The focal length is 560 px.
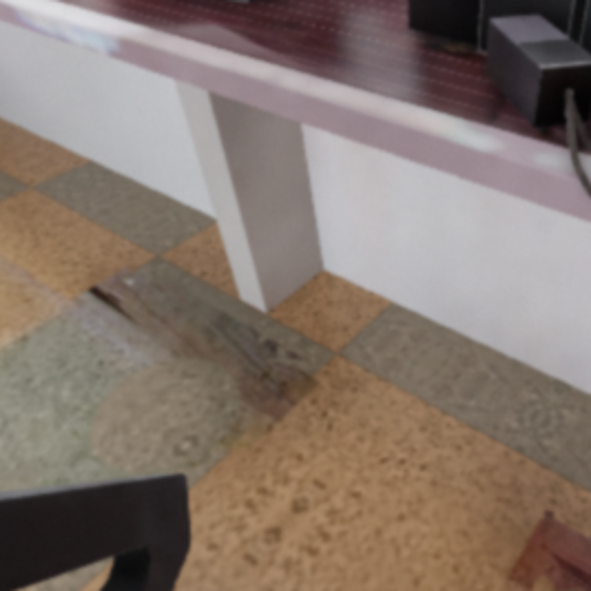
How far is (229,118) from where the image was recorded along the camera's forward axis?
1334mm

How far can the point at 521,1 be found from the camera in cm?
51.5

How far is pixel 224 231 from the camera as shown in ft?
5.146

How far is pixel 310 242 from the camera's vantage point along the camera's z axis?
169.3 cm

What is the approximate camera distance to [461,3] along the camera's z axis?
1.909 ft

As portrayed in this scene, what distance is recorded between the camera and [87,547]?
79 millimetres
